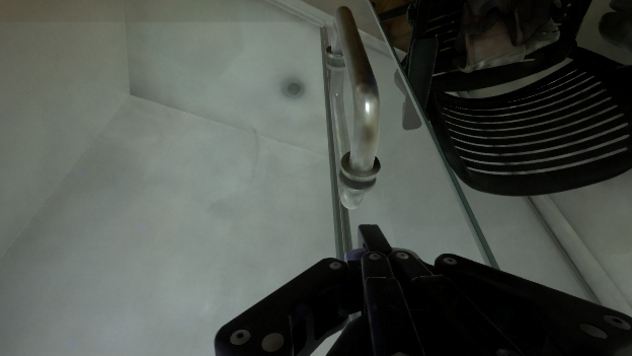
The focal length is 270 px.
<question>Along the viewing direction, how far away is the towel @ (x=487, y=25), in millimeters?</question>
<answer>Depth: 664 mm.</answer>
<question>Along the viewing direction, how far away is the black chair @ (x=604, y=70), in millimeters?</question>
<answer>The camera is 671 mm from the black chair @ (x=604, y=70).</answer>
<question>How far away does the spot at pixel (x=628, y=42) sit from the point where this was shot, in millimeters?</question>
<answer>Around 721 mm.</answer>
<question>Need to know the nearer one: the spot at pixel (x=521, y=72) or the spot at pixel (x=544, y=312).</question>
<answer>It's the spot at pixel (x=544, y=312).</answer>
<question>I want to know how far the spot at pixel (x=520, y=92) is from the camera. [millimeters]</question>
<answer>Approximately 800 mm.</answer>
